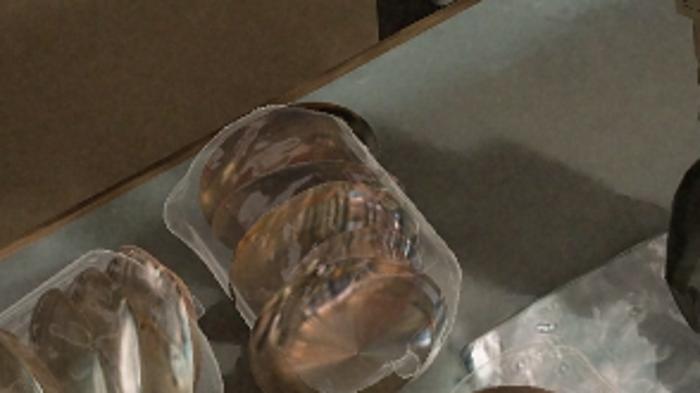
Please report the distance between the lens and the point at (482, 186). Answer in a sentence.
Measured from the camera, the point at (482, 186) is 29.4 in away.
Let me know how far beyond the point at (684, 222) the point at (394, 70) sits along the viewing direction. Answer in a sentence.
The difference in camera distance, the point at (394, 70) minus the point at (684, 222), is 7.9 in.
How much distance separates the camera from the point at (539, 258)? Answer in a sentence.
The point at (539, 258) has a depth from the camera of 27.8 in.
